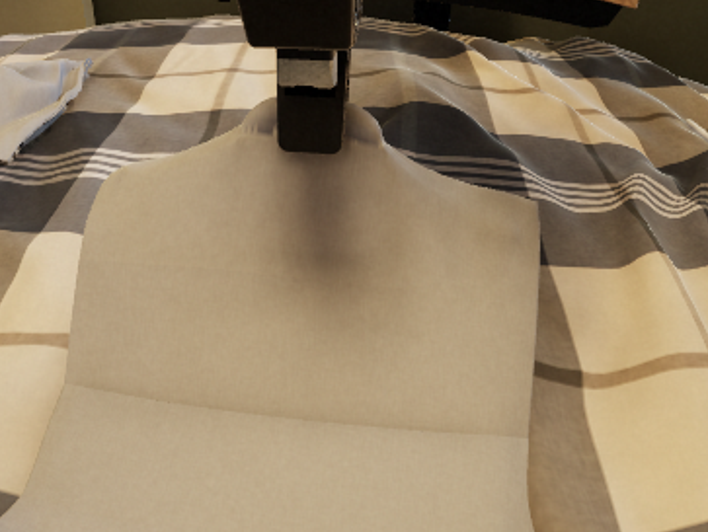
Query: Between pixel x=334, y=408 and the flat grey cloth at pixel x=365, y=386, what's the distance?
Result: 1.3 cm
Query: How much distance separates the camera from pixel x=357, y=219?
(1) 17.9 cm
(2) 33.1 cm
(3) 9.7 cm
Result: 1
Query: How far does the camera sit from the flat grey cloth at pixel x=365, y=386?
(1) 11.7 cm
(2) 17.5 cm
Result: 2
